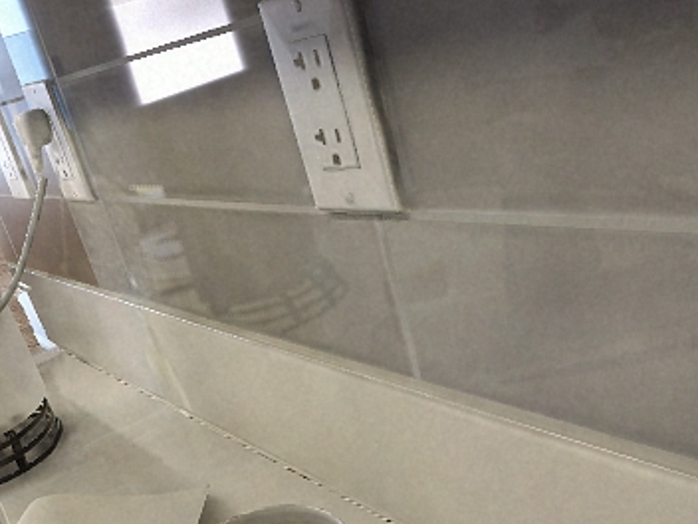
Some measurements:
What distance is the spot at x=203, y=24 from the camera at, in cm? About 51.3 cm
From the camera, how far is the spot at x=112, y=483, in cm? About 67.4 cm
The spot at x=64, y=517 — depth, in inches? About 23.6 in
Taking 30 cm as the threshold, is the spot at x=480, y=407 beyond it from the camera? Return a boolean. True
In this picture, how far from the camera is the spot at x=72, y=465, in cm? About 72.5 cm
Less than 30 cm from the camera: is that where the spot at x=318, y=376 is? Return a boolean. False
